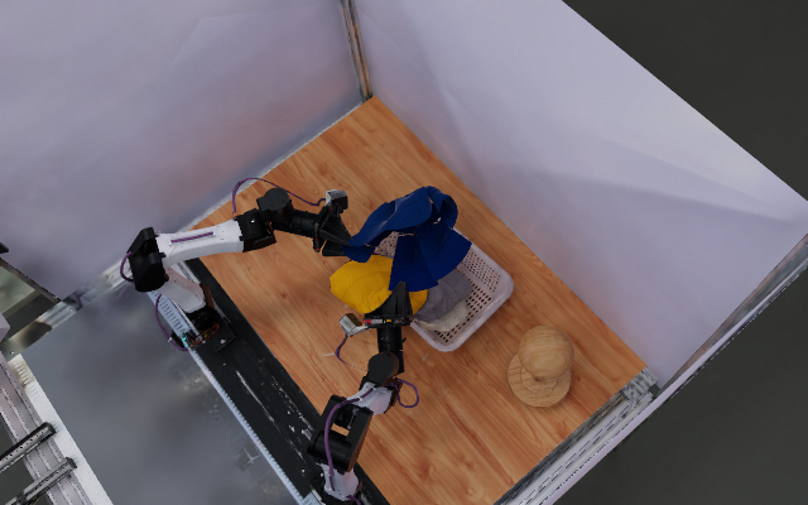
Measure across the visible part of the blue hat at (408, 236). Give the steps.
Actual size ~ 22.0 cm
Edge pixels: (378, 206), (446, 274)
Size in pixels = sqrt((446 - 378)**2 + (274 - 206)**2) = 96 px
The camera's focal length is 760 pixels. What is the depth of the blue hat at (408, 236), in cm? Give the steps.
Depth = focal length * actual size / size in pixels = 760 * 22.0 / 96 = 174.2 cm
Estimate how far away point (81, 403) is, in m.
1.971
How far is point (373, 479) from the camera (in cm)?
184.0
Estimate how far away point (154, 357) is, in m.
2.005
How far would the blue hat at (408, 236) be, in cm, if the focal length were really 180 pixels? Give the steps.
Depth = focal length * actual size / size in pixels = 180 * 22.0 / 96 = 41.2 cm
